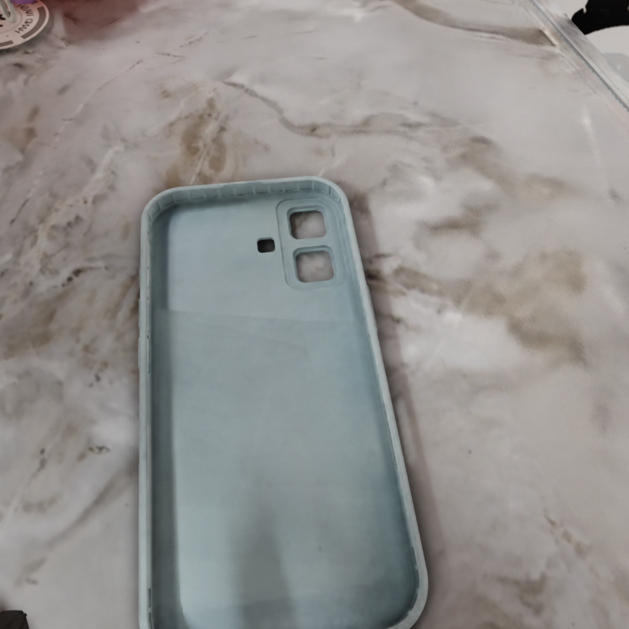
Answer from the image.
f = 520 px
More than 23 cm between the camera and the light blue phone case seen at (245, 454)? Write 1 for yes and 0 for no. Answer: 0
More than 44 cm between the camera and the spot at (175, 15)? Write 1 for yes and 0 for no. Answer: 0
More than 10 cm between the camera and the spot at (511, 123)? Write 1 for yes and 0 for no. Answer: 1
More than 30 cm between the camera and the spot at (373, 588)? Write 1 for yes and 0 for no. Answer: 0
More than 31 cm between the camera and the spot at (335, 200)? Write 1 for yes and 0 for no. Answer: 0
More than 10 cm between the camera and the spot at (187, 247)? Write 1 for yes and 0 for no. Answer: 1
